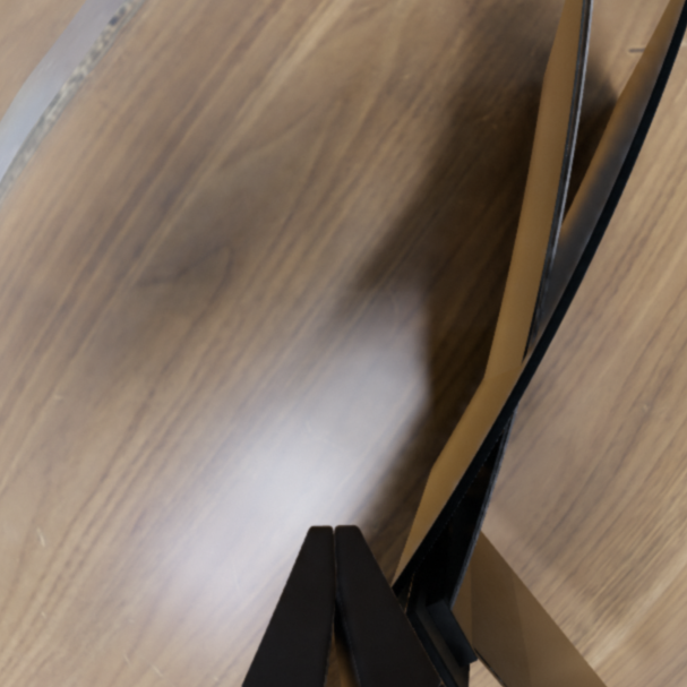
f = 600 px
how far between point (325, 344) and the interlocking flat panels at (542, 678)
~141 millimetres.

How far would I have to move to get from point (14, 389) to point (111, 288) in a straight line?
~63 millimetres.

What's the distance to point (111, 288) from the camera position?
~222 millimetres.

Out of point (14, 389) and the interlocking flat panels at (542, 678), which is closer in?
The interlocking flat panels at (542, 678).

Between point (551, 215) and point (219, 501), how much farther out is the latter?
~117 millimetres.

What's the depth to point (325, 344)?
~229 millimetres.

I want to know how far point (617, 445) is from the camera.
~240 millimetres.

